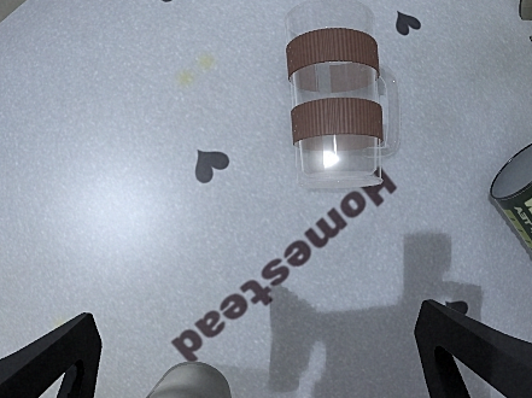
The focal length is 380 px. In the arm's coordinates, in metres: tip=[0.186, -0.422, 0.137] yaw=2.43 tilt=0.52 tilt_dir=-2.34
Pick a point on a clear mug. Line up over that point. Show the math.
Clear mug: pixel (352, 126)
Going straight down, the gripper lands at: (244, 268)
Offset right in the picture ≈ 0.071 m
Offset up in the picture ≈ 0.093 m
Picture right, in the arm's axes = (cos(yaw), sin(yaw)) = (cos(2.43), sin(2.43)) = (-0.757, 0.653)
Picture up, in the arm's axes = (-sin(yaw), cos(yaw)) = (-0.653, -0.757)
Move = offset right × picture right + offset up × picture up = 0.071 × (-0.757, 0.653) + 0.093 × (-0.653, -0.757) = (-0.114, -0.024) m
Target = tip + move = (0.186, -0.422) + (-0.114, -0.024) = (0.072, -0.446) m
Length of the move = √((-0.114)² + (-0.024)²) = 0.116 m
Lined up before moving (within 0.02 m)? 0.116 ≥ 0.02, so no
